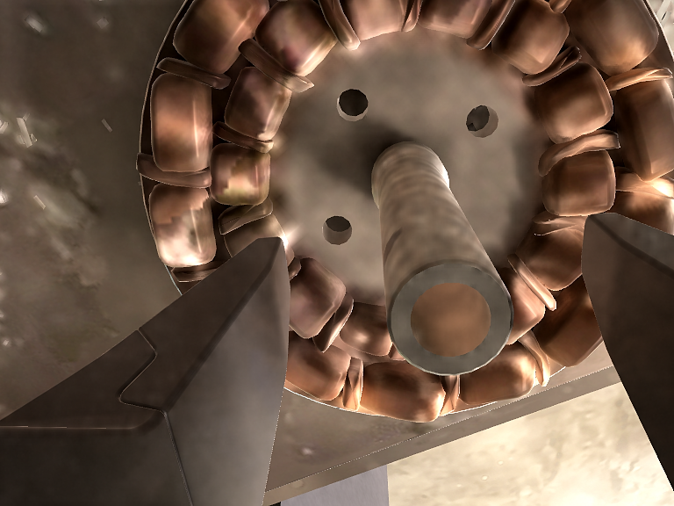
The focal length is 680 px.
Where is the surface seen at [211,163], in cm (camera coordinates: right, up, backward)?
(-3.1, 2.2, -17.0)

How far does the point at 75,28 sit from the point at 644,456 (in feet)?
5.319

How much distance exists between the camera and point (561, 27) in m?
0.156

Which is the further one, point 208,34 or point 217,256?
point 217,256

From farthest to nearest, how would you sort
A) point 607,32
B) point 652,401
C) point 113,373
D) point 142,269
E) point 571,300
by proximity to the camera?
point 142,269 → point 571,300 → point 607,32 → point 652,401 → point 113,373

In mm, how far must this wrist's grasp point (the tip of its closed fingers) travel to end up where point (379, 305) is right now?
74

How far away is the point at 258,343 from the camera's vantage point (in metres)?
0.088

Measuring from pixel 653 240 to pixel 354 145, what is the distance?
0.093 metres

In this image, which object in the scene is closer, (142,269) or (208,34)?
(208,34)

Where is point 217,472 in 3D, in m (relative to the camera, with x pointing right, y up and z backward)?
(-0.013, -0.023, -0.073)

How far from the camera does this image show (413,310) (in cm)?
9.5

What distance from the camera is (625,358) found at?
0.094 meters

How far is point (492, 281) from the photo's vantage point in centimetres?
8.1

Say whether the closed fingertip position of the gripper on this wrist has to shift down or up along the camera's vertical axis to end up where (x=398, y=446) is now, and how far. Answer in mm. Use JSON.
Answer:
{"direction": "down", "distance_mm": 80}

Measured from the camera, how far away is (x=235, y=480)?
79 mm

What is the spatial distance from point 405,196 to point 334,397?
0.083m

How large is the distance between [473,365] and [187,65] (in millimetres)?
110

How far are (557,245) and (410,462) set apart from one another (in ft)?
4.590

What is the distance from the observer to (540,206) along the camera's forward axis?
173 millimetres

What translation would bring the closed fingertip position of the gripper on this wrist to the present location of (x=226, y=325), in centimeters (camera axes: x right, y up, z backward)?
(-2.8, -0.8, 3.3)

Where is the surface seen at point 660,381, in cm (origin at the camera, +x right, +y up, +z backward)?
(4.1, -1.6, -8.5)

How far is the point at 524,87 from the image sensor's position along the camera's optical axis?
0.165 m

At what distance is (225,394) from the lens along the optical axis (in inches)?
2.96

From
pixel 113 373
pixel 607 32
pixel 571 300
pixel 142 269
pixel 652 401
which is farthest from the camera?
pixel 142 269

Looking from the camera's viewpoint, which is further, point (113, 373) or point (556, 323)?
point (556, 323)

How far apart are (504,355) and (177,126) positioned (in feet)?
0.334

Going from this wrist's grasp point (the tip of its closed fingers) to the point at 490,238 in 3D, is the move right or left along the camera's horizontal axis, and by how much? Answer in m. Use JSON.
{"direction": "right", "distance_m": 0.024}
